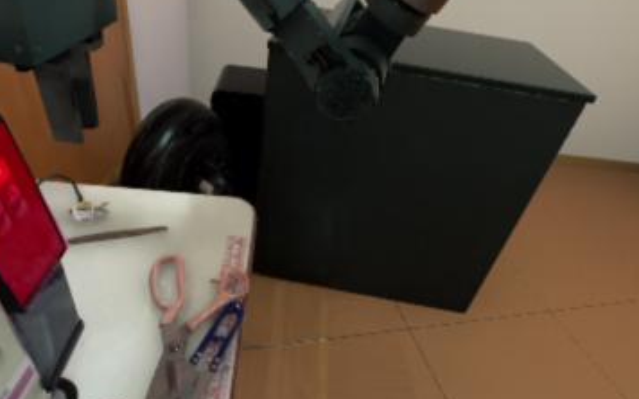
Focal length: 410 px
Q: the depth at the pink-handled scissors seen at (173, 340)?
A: 37.3 cm.
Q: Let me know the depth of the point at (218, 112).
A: 143.3 cm.
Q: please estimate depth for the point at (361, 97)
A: 38.2 cm.
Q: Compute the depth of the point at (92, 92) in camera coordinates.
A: 36.8 cm.
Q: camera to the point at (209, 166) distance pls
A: 119.4 cm.
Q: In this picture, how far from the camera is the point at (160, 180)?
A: 105.1 cm.
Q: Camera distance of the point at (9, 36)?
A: 25.4 cm.
